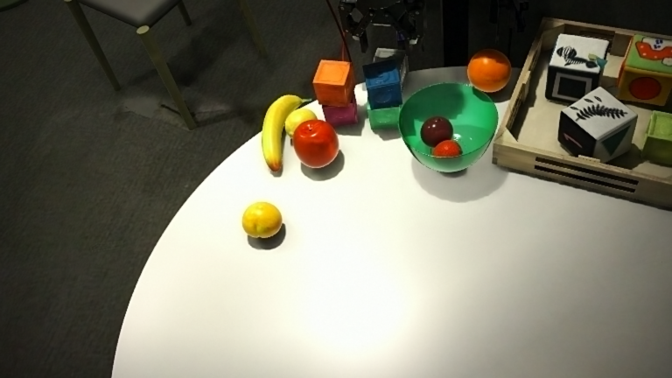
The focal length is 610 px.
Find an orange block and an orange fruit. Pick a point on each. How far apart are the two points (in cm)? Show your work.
Orange block: at (325, 83), depth ≈ 100.2 cm
Orange fruit: at (482, 73), depth ≈ 102.6 cm
Offset across the image ≈ 26.2 cm
Depth offset = 102.6 − 100.2 = 2.4 cm
Straight-line distance = √(offset across the image² + depth offset²) = √(26.2² + 2.4²) = 26.3 cm
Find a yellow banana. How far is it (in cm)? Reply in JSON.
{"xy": [269, 133], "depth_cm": 105.2}
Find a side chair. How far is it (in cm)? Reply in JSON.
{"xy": [129, 14], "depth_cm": 190.8}
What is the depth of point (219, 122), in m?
2.199
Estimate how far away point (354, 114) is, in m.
1.061
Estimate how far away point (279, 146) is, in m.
1.052
